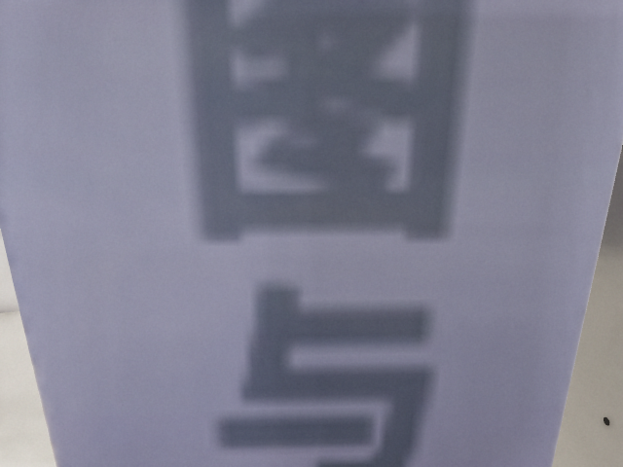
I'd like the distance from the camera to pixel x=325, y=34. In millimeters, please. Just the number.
24

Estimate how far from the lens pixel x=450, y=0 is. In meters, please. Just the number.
0.024

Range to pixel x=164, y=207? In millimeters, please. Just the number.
27

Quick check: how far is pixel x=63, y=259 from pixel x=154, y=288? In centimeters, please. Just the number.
0.5

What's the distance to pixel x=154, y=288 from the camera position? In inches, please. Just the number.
1.1

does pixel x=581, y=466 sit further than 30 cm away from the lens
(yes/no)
no

